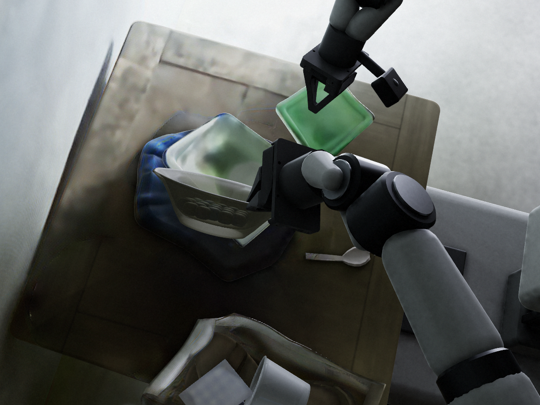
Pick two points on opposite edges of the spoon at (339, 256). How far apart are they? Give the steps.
Physical size ≈ 10.7 cm
Endpoints: (305, 256), (369, 256)
Size in pixels = 369 − 305 = 64 px
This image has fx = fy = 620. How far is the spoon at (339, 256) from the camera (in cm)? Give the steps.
Depth = focal length × physical size ÷ size in pixels = 620 × 10.7 ÷ 64 = 103.7 cm
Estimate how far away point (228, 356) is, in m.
0.930
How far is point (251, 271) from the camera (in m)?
1.007
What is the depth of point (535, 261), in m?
0.907
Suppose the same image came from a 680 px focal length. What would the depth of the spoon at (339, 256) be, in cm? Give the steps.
Depth = focal length × physical size ÷ size in pixels = 680 × 10.7 ÷ 64 = 113.7 cm
